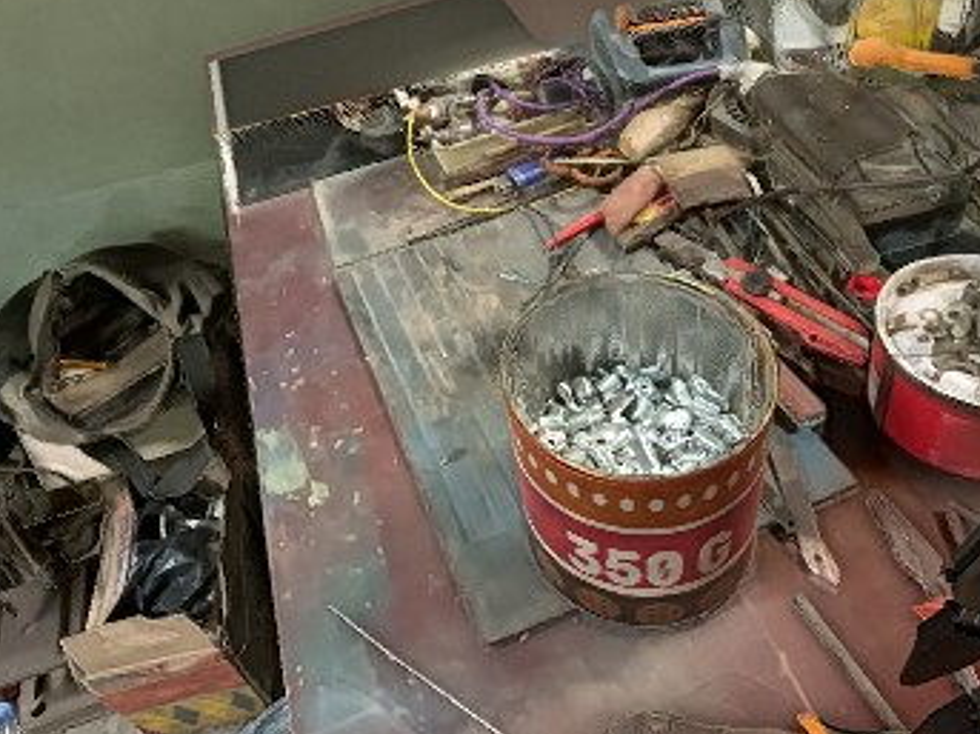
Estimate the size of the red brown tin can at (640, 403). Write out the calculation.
Actual size: about 21.3 cm
Edge pixels: (640, 269), (640, 628)
Size in pixels = 628 - 269 = 359 px
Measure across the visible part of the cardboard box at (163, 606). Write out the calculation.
Actual size: about 36.8 cm
Edge pixels: (140, 508), (192, 730)
Size in pixels = sqrt((192 - 140)^2 + (730 - 508)^2) = 228 px
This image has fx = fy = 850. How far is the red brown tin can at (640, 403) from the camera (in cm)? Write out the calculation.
Depth = focal length * actual size / size in pixels = 850 * 21.3 / 359 = 50.4 cm
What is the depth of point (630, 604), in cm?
49.5
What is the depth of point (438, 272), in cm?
78.2
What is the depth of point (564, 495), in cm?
44.8
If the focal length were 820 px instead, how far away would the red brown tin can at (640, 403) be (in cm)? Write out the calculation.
Depth = focal length * actual size / size in pixels = 820 * 21.3 / 359 = 48.7 cm
